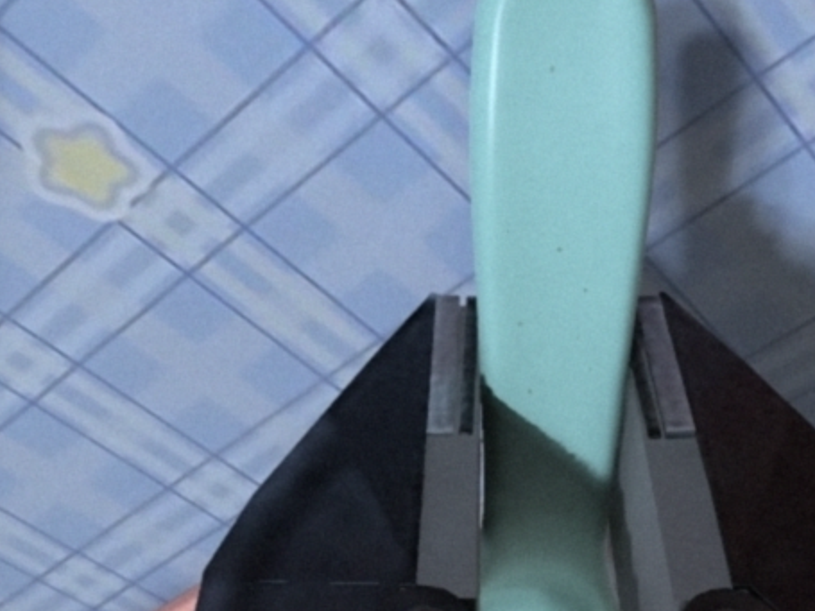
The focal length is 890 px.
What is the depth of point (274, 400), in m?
0.186
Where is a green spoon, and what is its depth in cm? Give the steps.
Position in the image: (525, 133)
Endpoints: (476, 289), (639, 289)
Span in pixels = 639 − 476 = 163 px
Actual span ≈ 1.6 cm
Depth = focal length × actual span ÷ span in pixels = 890 × 1.6 ÷ 163 = 8.7 cm
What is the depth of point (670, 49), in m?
0.143
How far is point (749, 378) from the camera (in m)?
0.089
